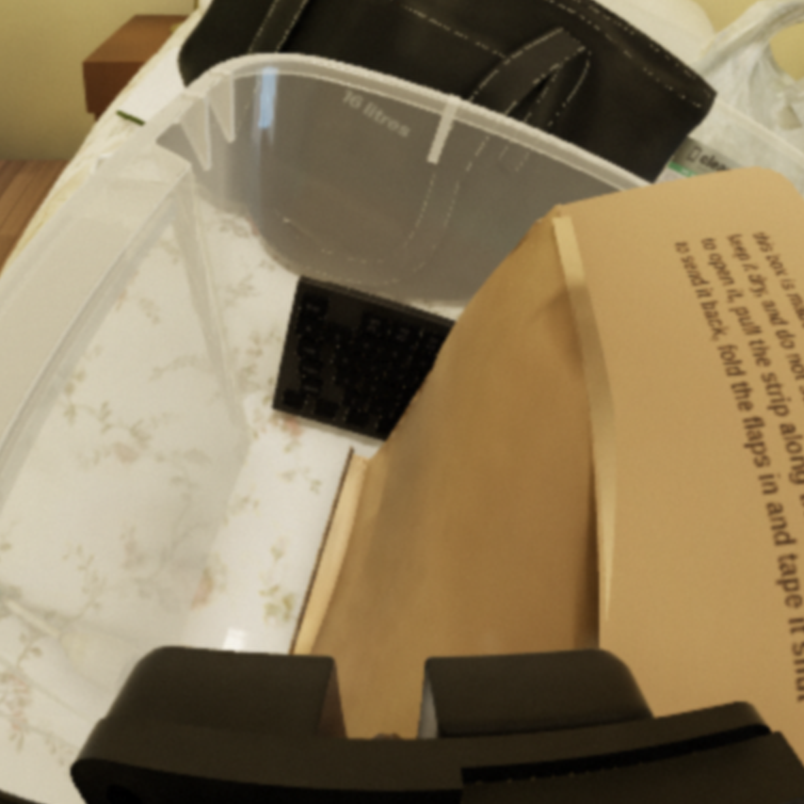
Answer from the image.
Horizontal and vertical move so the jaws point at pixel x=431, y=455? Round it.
Right 2 cm, up 5 cm
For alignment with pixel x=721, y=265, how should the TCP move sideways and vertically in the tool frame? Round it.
Right 11 cm, up 14 cm
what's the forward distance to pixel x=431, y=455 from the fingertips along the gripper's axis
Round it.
12 cm
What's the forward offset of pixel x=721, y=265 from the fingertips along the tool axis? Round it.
5 cm
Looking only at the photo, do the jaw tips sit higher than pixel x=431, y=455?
No
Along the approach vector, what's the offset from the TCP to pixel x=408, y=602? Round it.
8 cm
